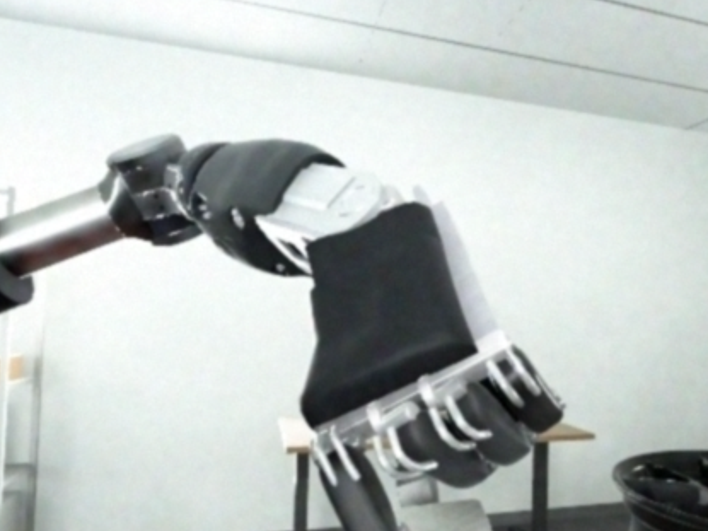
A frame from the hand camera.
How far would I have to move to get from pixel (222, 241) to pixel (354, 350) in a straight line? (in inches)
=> The direct distance between pixel (222, 241) and pixel (354, 350) works out to 8.5 in.
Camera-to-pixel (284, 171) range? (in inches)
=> In camera coordinates, pixel (284, 171) has a depth of 12.6 in.
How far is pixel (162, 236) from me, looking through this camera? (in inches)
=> In this image, the depth of pixel (162, 236) is roughly 19.1 in.
